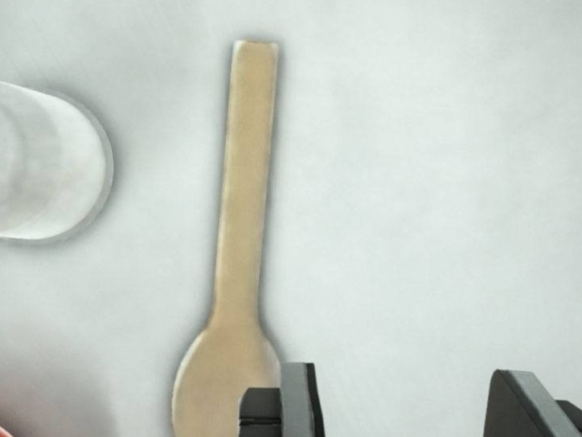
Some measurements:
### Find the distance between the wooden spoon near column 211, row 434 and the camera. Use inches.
The picture puts the wooden spoon near column 211, row 434 at a depth of 10.5 inches.

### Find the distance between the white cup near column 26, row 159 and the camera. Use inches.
The picture puts the white cup near column 26, row 159 at a depth of 7.9 inches.

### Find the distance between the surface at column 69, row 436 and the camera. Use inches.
The picture puts the surface at column 69, row 436 at a depth of 10.6 inches.

